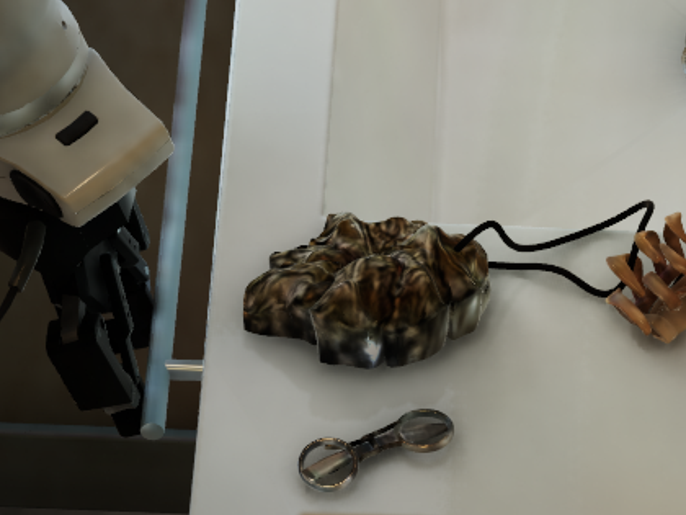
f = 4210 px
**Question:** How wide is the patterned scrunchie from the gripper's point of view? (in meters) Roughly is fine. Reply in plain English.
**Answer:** Best guess: 0.1 m.

